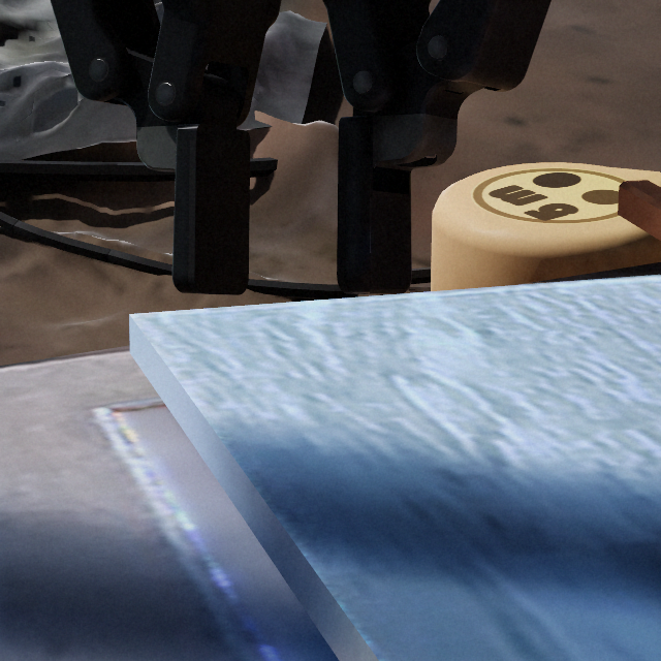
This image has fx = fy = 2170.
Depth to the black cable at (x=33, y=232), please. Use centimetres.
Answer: Around 66.0cm.
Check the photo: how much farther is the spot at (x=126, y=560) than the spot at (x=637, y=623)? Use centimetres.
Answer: It's 6.1cm deeper.
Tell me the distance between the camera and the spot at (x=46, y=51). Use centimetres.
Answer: Close to 79.4cm.
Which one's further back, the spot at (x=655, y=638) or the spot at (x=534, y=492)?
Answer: The farther one is the spot at (x=534, y=492).
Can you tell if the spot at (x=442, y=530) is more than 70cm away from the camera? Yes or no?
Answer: No.
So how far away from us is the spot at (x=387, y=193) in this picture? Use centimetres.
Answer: About 47.0cm from the camera.
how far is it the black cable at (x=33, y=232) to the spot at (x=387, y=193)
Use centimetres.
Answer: Around 21.6cm, point to point.
